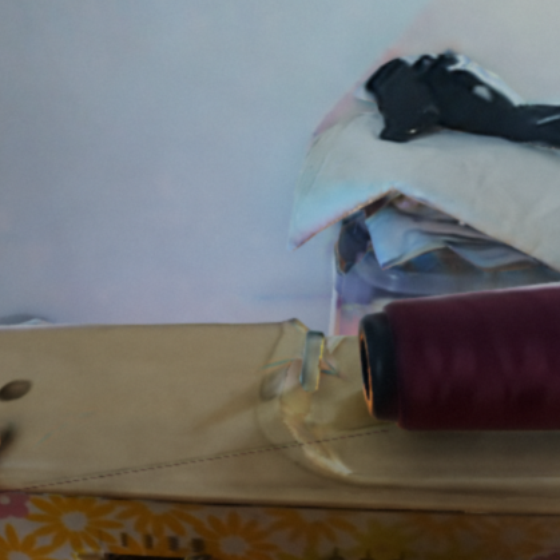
Measured from the camera, the cream cloth at pixel x=479, y=175 is 13 inches away.
The offset in depth of the surface at x=191, y=329 relative to the maroon thread cone at pixel x=559, y=342 is 3 inches.
The black cloth at pixel x=405, y=80 is at a depth of 16 inches.
From where the picture was taken, the surface at x=449, y=503 is about 6 inches away.
Measured point to point, the maroon thread cone at pixel x=559, y=342 and the cream cloth at pixel x=479, y=175 are 8 inches apart.
The depth of the surface at x=203, y=463 is 6 inches.
Going straight from the surface at x=203, y=463 to the black cloth at pixel x=405, y=80 covers 14 inches.
The direct distance between the surface at x=275, y=491 and the surface at x=449, y=503 works out to 2 inches.
